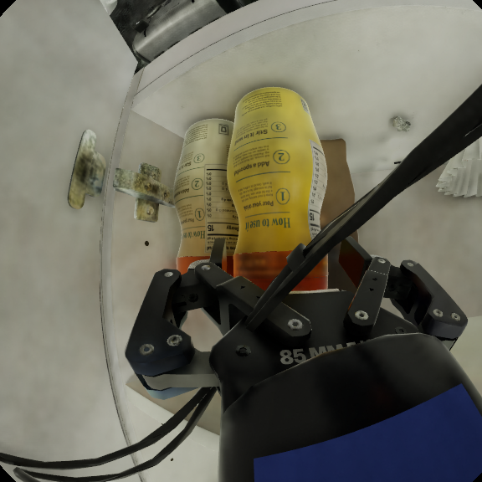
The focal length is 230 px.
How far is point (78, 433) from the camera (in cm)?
8.9
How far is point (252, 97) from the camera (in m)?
0.165
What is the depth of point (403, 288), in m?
0.110
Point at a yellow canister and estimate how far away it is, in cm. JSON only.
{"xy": [281, 135], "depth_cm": 14.7}
